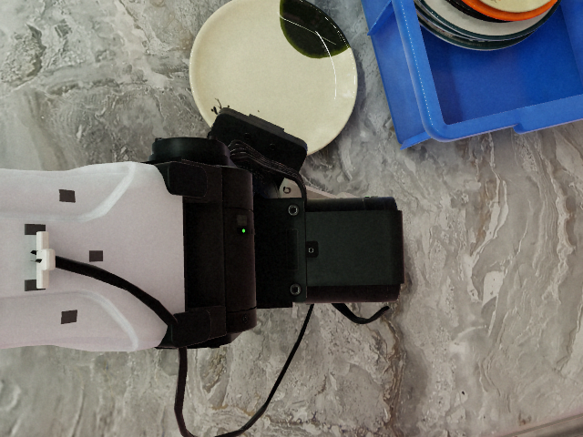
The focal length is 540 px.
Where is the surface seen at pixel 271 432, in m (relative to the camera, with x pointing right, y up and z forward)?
(-0.018, -0.188, 0.474)

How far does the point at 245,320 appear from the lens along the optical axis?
0.711 ft

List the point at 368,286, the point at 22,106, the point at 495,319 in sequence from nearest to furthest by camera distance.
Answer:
the point at 368,286 < the point at 22,106 < the point at 495,319

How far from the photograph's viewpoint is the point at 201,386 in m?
0.47

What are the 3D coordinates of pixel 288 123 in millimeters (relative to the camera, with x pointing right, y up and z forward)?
(-3, 86, 492)

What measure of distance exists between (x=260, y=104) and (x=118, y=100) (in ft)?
0.40

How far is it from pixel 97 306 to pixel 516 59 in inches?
20.27

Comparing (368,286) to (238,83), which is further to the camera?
(238,83)

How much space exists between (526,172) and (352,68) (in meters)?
0.21

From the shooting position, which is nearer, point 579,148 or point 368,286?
point 368,286

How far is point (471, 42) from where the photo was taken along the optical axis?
0.51 m

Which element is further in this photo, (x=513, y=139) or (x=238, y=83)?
(x=513, y=139)

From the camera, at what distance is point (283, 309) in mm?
484

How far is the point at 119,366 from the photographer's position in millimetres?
453

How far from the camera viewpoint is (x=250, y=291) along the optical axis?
0.734 feet

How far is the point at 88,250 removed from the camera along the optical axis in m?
0.15

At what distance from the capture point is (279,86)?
0.49m

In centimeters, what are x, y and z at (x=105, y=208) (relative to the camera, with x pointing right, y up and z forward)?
(-5.5, 0.3, 16.1)

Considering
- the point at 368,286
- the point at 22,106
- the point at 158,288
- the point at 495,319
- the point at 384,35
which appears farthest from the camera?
the point at 495,319

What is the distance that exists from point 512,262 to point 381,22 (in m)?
0.26

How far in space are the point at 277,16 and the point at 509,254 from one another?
12.54 inches

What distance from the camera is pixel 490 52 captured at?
539mm

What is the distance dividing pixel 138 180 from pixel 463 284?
1.361 feet
